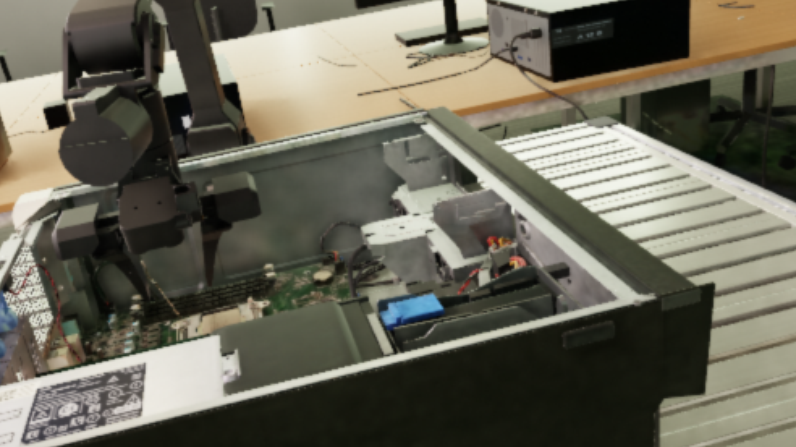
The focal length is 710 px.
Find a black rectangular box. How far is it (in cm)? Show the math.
Position in the image: (419, 310)
Edge pixels: (381, 321), (557, 294)
Size in pixels = sqrt((557 - 381)^2 + (321 - 294)^2) = 178 px
Real size: about 11.0 cm
Distance = focal length * real size / size in pixels = 710 * 11.0 / 178 = 43.9 cm
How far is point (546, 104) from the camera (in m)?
1.494
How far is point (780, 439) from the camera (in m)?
0.499
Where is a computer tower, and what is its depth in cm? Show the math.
Position in the image: (610, 38)
Edge pixels: (490, 45), (690, 9)
Size in pixels = sqrt((690 - 490)^2 + (45 - 9)^2) = 203 px
Real size: about 45.2 cm
Distance = focal length * real size / size in pixels = 710 * 45.2 / 203 = 158.1 cm
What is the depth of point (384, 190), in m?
0.796
